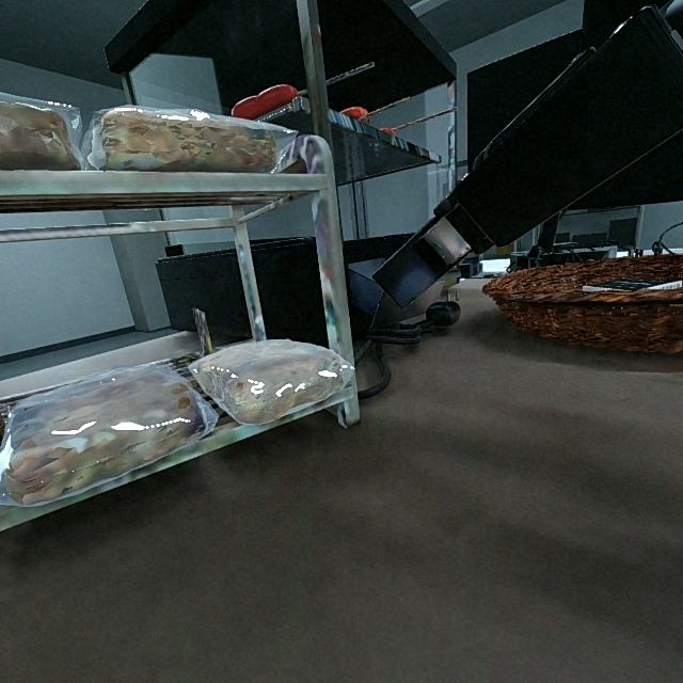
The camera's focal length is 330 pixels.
**Depth to the brown basket at <664, 321>, please. Report lengths in millimetres.**
around 271mm

**Is the distance from the camera to the dark cord at <381, 386> smaller than the distance from the camera to the wire rack at <38, 188>? (Y/N)**
N

**Distance between the brown basket at <664, 321> and the wire rack at <38, 188> please
Report lengths in millimetres.**
around 405mm

**Work out how far the dark cord at <381, 386> is from the spot at <235, 425>. Report lengths in millimetres.**
around 126mm

**So how far away from us is the spot at <601, 287> in this picture? Report lengths in millimetres.**
around 369mm

**quick q: the spot at <661, 551> under 53mm from the cam? (Y/N)**
N

